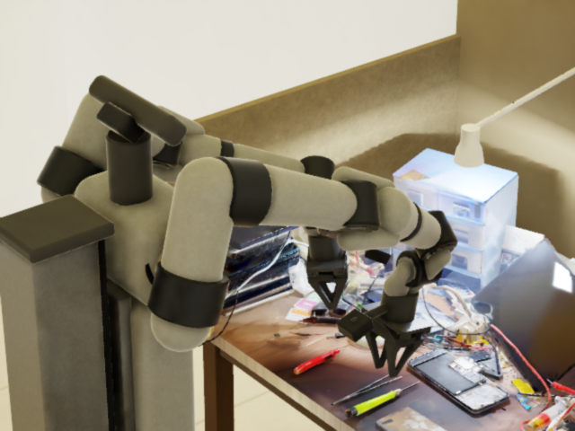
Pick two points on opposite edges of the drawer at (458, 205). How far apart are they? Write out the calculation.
Physical size: about 8.7 cm
Opposite edges: (438, 200), (484, 213)
Size in pixels = sqrt((484 - 438)^2 + (213 - 200)^2) = 48 px
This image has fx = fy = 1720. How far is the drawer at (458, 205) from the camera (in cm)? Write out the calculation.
Depth = focal length * physical size / size in pixels = 1720 * 8.7 / 48 = 311.7 cm
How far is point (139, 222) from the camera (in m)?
2.246
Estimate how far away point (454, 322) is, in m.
2.954
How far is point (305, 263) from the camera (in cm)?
310.1
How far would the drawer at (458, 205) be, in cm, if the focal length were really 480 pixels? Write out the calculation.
Depth = focal length * physical size / size in pixels = 480 * 8.7 / 48 = 87.0 cm
